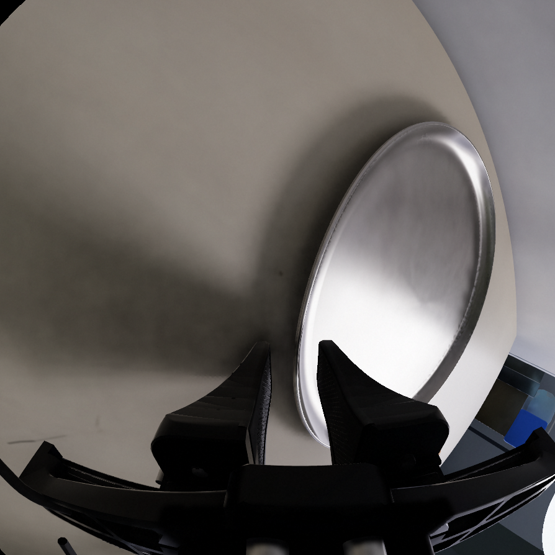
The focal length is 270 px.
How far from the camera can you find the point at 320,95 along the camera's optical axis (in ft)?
0.327

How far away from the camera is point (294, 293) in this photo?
0.400 feet

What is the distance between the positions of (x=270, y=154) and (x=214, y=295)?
5.9 cm

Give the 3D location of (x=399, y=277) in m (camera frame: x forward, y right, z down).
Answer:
(0.159, 0.077, 0.000)

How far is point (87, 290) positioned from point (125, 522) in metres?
0.074

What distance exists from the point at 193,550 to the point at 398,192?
0.555ft

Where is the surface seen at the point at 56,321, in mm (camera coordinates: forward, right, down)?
(74, -80, 15)

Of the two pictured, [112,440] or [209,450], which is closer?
[209,450]

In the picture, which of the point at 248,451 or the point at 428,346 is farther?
the point at 428,346

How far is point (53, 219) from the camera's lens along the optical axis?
6.6 centimetres

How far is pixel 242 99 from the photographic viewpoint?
86mm

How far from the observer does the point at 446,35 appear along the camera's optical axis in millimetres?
118

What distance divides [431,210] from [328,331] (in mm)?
110

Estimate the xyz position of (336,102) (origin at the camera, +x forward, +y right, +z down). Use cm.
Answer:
(10.4, 2.6, -8.1)

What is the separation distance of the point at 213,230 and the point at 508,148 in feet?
0.943

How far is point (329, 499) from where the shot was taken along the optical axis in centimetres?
2.3

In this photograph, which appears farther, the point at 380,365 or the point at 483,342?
the point at 483,342

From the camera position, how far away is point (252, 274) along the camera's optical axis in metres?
0.109

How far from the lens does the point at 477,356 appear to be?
1.142 feet

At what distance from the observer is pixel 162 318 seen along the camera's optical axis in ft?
0.311

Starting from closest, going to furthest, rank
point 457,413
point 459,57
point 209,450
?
point 209,450, point 459,57, point 457,413

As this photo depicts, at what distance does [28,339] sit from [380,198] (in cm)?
17.2

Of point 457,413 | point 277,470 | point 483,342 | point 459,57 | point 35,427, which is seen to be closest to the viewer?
point 277,470
